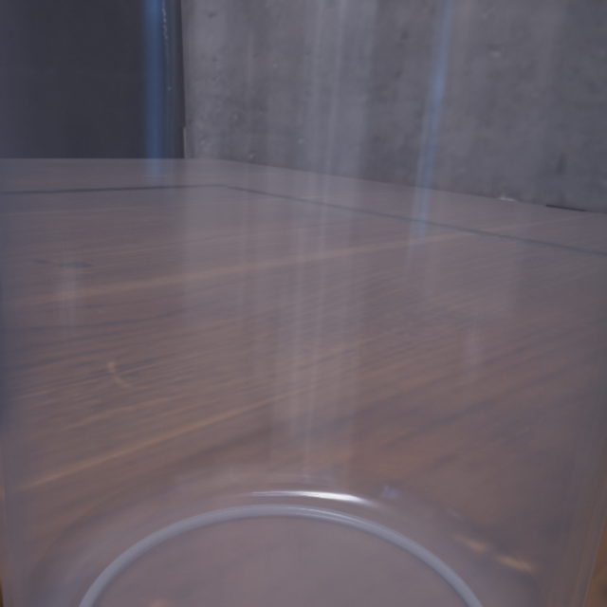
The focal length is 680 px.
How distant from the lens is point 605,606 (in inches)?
3.95

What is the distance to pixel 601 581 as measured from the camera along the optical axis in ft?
0.35

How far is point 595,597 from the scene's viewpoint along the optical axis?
0.336ft

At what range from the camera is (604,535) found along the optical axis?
11.8cm

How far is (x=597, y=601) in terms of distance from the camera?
0.332 feet

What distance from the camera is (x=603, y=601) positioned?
10.1 centimetres

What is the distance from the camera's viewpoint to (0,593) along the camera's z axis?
9.4 centimetres

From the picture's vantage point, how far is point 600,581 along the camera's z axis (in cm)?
10.6

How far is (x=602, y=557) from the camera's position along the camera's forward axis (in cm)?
11.2
